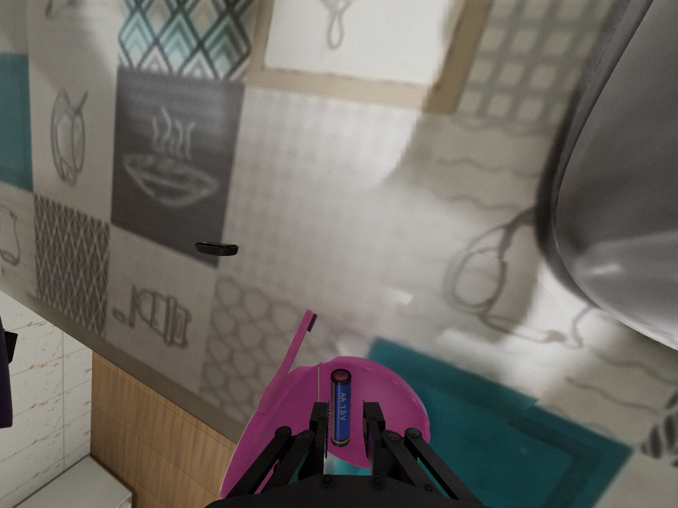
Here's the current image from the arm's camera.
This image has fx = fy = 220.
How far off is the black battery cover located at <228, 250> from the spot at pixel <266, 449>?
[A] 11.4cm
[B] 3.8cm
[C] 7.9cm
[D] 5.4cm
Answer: [A]
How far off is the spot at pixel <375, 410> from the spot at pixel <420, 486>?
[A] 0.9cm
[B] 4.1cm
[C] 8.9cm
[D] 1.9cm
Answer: [B]
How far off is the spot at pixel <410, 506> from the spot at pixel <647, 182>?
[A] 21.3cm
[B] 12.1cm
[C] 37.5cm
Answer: [B]
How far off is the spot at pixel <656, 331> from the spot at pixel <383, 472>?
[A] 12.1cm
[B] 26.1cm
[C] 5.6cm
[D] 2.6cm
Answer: [A]
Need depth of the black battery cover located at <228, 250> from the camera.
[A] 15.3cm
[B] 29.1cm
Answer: [A]
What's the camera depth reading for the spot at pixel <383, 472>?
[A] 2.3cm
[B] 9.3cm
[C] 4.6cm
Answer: [B]
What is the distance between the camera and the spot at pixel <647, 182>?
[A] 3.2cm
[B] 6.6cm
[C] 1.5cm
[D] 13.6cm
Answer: [B]
